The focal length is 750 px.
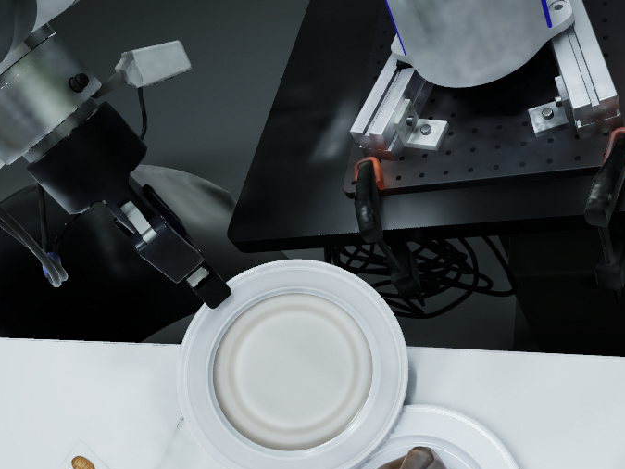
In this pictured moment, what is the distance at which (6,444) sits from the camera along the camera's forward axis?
32.73 inches

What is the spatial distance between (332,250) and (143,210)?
1.766ft

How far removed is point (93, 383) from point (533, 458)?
1.565 feet

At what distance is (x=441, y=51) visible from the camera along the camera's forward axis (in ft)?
2.360

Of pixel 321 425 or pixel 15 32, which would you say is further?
pixel 321 425

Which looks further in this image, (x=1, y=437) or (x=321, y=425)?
(x=1, y=437)

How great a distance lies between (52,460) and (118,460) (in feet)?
0.283

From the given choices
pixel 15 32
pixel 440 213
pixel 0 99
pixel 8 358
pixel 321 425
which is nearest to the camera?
pixel 15 32

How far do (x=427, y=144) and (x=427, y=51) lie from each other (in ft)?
0.314

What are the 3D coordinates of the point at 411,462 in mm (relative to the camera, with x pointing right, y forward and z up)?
(78, 594, -179)

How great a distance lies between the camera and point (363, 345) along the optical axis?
63.3 centimetres

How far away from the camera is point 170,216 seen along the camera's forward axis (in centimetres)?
56.2

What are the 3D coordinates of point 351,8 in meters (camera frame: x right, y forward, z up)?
(0.052, 0.995, 0.298)

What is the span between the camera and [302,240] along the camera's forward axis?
0.817 m

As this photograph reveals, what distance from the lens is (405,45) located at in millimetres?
769

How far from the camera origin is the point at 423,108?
2.688ft

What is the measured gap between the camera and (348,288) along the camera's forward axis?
61.9 cm

